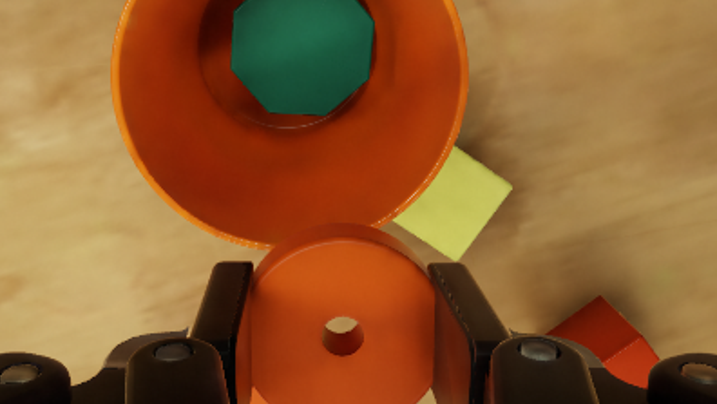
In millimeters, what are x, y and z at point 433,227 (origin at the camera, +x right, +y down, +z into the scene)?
(22, 7, 243)

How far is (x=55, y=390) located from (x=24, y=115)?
0.176 metres

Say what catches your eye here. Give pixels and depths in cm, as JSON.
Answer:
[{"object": "orange disk", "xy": [339, 256], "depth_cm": 14.0}, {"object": "green octagonal block", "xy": [294, 19], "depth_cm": 20.8}]

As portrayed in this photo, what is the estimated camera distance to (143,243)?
26.5 centimetres

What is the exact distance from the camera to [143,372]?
9.9 cm

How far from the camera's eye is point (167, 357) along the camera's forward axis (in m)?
0.103

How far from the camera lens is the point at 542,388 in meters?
0.099

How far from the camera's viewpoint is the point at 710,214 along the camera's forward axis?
11.06 inches

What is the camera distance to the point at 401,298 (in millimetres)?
143

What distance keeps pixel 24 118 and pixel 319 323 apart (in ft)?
0.505

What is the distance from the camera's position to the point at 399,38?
221 millimetres

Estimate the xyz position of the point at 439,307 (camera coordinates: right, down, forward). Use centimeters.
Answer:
(1.3, 1.7, 13.9)

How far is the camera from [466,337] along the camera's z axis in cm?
11.9

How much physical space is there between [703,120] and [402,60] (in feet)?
0.371
